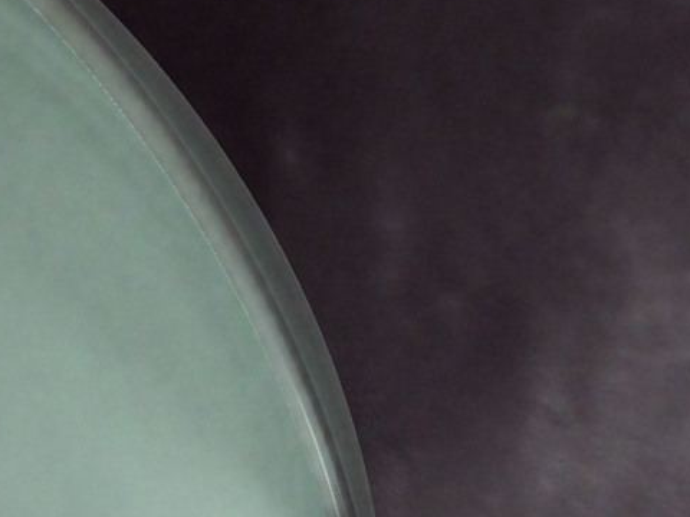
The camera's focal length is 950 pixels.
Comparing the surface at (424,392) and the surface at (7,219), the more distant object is the surface at (424,392).
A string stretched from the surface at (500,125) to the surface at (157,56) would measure 3in.
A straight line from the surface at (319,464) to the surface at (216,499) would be 2in long.
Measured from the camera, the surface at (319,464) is 4in away.
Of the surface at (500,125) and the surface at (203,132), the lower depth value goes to the surface at (203,132).
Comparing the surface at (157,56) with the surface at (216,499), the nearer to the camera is the surface at (216,499).
